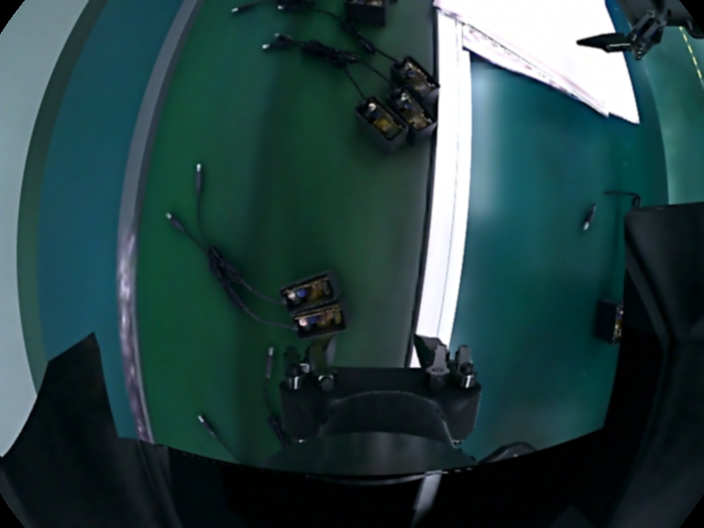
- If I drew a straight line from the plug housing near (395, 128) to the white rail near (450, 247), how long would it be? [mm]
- About 126 mm.
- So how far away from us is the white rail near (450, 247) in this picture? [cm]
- About 27 cm.
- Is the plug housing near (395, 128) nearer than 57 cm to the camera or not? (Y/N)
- Y.
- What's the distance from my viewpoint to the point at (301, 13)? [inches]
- About 11 in.
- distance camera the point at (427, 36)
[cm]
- About 27 cm.
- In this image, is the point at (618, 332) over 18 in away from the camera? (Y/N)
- N.
